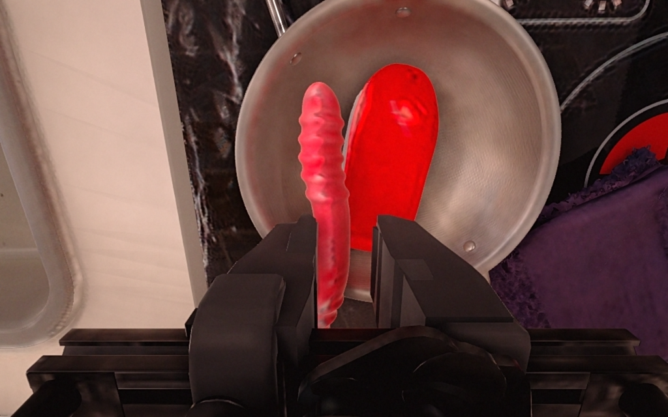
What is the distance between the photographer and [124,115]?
5.41 inches

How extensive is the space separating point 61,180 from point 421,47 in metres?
0.150

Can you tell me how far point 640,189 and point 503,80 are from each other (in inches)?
2.50

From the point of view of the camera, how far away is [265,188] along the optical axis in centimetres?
11.9

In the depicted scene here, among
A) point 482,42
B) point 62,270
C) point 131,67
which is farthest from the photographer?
point 62,270

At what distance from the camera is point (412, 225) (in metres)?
0.087

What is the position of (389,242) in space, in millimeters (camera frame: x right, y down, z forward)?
(12, 7, 76)

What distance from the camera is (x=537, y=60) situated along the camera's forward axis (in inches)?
3.90

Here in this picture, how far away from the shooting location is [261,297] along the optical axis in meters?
0.054

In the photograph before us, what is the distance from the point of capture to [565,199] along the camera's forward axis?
0.463 ft

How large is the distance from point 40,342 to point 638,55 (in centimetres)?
27.8

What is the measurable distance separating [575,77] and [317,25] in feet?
0.323

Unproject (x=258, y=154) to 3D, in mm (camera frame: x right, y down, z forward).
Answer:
(-24, -17, 113)

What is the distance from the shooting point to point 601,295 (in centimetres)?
13.6

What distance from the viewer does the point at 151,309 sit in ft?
0.551

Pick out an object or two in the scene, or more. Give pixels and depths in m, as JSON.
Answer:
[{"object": "spoon", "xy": [333, 256], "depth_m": 0.103}]

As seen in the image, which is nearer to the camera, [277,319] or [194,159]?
[277,319]
